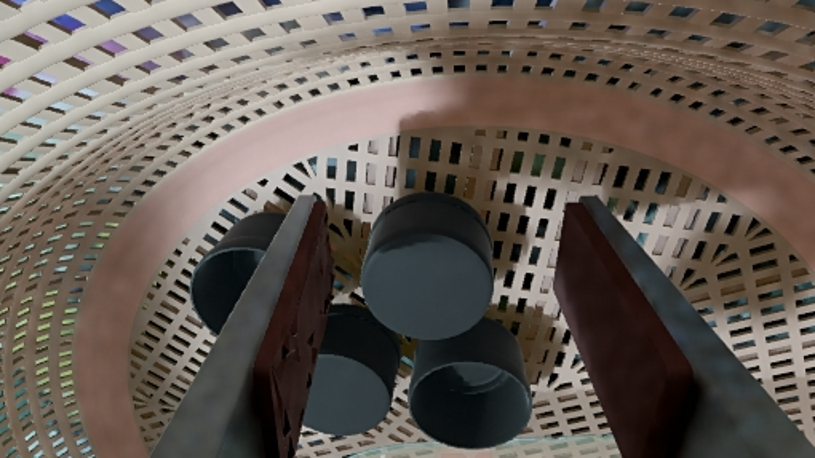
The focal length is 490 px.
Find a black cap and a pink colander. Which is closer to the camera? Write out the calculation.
Black cap: at (422, 244), depth ≈ 11.1 cm
Pink colander: at (112, 329), depth ≈ 15.6 cm
Compare the depths: 11.1 < 15.6
Closer to the camera: black cap
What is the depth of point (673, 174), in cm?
12.0
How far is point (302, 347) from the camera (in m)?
0.074
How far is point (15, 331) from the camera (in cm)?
13.5
